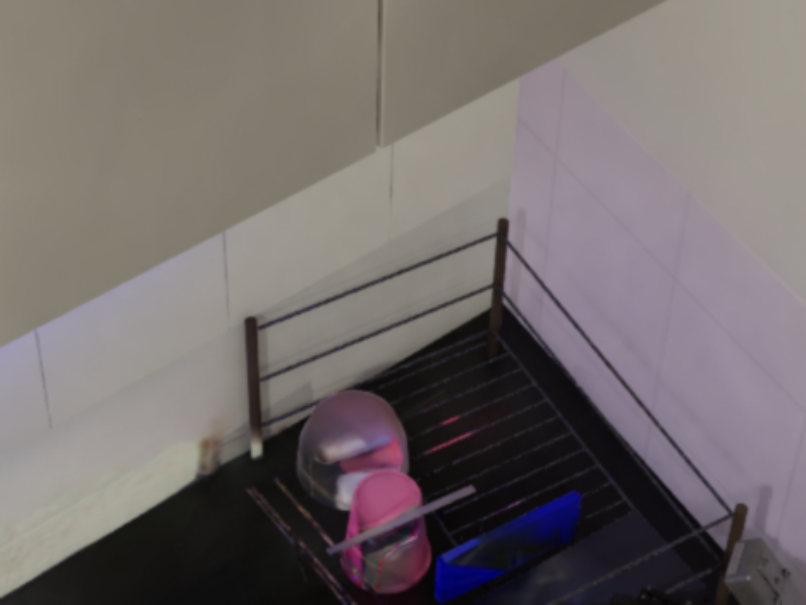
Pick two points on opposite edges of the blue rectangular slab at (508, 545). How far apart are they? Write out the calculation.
True size ~ 16.1 cm
Edges: (435, 582), (579, 510)
Apparent size = sqrt((579 - 435)**2 + (582 - 510)**2) = 161 px
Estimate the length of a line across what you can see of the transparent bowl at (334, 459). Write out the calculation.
True size ~ 11.8 cm
Edges: (299, 478), (396, 416)
Apparent size = sqrt((396 - 299)**2 + (478 - 416)**2) = 115 px
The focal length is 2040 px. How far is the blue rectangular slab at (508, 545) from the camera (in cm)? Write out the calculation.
Depth = focal length * true size / apparent size = 2040 * 16.1 / 161 = 204.0 cm
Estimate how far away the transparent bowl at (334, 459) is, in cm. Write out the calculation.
Depth = focal length * true size / apparent size = 2040 * 11.8 / 115 = 209.3 cm
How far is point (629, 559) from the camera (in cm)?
199.3
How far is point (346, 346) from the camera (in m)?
2.097
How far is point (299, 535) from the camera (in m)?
2.073
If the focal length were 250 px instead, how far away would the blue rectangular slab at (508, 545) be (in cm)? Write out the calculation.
Depth = focal length * true size / apparent size = 250 * 16.1 / 161 = 25.0 cm
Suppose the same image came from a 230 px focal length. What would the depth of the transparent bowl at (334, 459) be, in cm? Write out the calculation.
Depth = focal length * true size / apparent size = 230 * 11.8 / 115 = 23.6 cm
